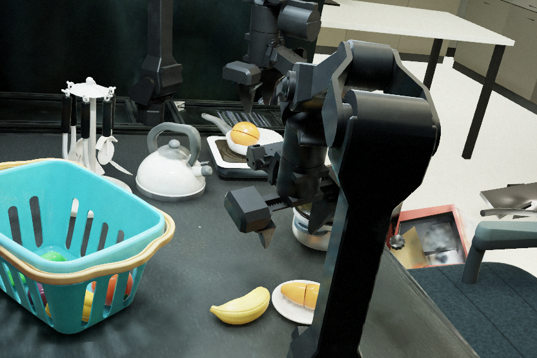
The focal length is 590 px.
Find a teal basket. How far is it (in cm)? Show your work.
Location: (120, 215)
Edge pixels: (23, 306), (100, 175)
Apparent span = sqrt((100 - 23)^2 + (306 - 175)^2) = 152 px
Physical span ≈ 19.4 cm
Depth = focal length * physical span / apparent span = 590 * 19.4 / 152 = 75.3 cm
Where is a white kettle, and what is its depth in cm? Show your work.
Location: (162, 170)
Edge pixels: (166, 201), (188, 124)
Apparent span = sqrt((188 - 166)^2 + (201 - 124)^2) = 80 px
Physical span ≈ 14.1 cm
Depth = focal length * physical span / apparent span = 590 * 14.1 / 80 = 104.0 cm
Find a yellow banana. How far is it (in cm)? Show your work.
Location: (252, 309)
Edge pixels: (219, 318), (269, 298)
Apparent span = sqrt((269 - 219)^2 + (318 - 298)^2) = 54 px
Physical span ≈ 7.6 cm
Depth = focal length * physical span / apparent span = 590 * 7.6 / 54 = 83.0 cm
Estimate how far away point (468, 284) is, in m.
1.47
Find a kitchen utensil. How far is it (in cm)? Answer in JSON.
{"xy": [68, 105], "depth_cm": 91.4}
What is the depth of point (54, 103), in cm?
134.5
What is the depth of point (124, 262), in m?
0.68
